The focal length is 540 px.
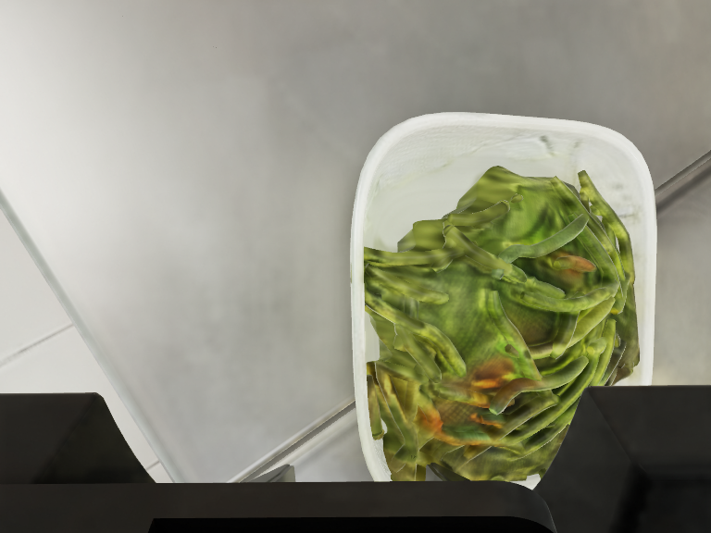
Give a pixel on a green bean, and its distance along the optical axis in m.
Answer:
(598, 315), 0.210 m

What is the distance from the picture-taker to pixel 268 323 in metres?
0.221

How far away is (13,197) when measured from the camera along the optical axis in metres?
0.183

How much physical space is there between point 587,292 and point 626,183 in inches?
2.44

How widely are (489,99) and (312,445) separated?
0.595 ft

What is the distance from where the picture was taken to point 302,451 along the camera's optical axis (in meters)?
0.229

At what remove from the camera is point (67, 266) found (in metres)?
0.190

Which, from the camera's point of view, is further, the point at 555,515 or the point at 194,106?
the point at 194,106

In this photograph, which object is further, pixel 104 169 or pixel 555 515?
pixel 104 169

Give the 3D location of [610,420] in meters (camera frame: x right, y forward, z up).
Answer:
(0.022, 0.047, -0.013)

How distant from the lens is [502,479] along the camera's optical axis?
21.6cm

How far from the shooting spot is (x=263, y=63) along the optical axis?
0.217 meters

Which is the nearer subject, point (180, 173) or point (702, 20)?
point (180, 173)

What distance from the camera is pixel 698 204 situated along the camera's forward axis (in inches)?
13.08

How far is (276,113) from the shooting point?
22.0 centimetres

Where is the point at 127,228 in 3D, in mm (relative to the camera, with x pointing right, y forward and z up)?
(-83, 198, 14)

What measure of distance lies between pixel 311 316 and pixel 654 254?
0.507 feet

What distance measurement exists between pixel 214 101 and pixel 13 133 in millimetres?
69
